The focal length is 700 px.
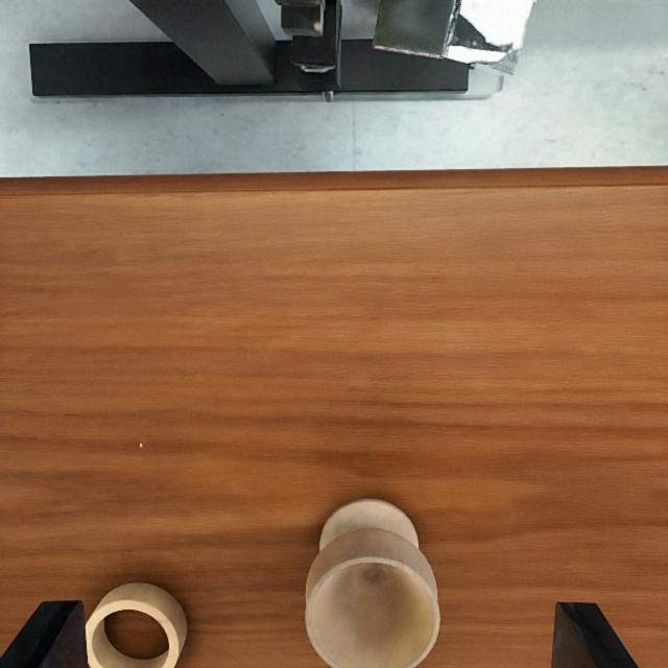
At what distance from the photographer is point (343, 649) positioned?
0.25m

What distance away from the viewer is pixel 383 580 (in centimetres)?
26.9

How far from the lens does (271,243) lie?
0.915ft

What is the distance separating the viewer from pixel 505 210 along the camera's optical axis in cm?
27.4

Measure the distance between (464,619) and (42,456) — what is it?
0.634 ft

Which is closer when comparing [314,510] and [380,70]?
[314,510]

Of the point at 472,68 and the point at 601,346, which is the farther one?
the point at 472,68

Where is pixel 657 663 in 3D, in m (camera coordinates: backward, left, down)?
(-0.303, -0.140, 0.142)

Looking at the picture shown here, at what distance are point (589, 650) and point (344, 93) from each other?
93.4cm

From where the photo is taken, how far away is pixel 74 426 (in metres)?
0.29

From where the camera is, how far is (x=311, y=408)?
0.29 m

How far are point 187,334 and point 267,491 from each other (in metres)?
0.07

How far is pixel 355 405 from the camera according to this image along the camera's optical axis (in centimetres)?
28.8

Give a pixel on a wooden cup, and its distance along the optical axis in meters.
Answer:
(365,598), 0.269 meters

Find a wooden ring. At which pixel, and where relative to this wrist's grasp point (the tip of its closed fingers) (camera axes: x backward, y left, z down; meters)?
[103,655], offset (-0.158, 0.095, 0.083)

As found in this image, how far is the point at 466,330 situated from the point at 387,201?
6.0cm

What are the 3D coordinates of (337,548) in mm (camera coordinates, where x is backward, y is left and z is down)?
(-249, -1, 76)

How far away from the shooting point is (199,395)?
0.951ft
